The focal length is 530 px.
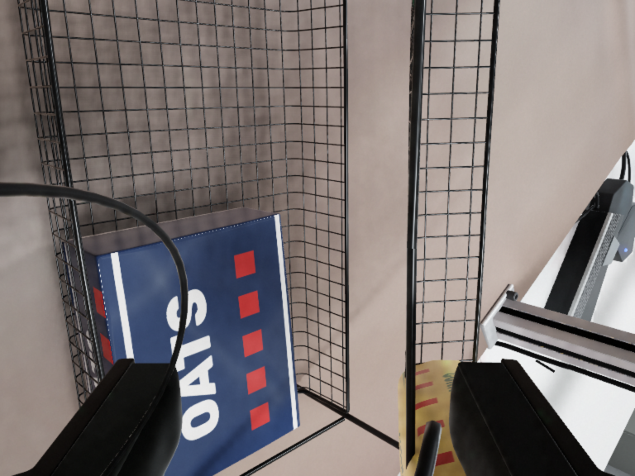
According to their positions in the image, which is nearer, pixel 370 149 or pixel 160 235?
pixel 160 235

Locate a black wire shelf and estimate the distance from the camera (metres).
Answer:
(56,104), 0.233 metres

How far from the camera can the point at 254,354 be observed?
33.9 cm

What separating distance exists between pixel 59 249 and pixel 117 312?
0.066 m

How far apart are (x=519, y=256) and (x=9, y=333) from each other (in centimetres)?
59.9

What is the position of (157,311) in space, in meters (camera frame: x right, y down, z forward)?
(-0.087, 0.040, 0.288)

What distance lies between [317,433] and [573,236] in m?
0.626

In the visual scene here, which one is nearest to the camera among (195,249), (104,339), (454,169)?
(104,339)

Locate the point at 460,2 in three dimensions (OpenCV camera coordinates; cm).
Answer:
(14.0, -23.0, 51.7)

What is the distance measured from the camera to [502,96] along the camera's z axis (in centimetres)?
60.1

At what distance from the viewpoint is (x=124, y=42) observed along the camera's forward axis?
31.0 centimetres

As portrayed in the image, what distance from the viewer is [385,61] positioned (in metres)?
0.462

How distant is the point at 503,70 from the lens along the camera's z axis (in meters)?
0.592

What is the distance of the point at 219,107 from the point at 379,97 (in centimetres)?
16.4

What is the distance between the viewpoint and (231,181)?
378 mm

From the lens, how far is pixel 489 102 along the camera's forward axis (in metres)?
0.273

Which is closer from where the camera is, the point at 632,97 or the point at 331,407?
the point at 331,407

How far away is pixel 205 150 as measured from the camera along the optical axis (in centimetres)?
35.9
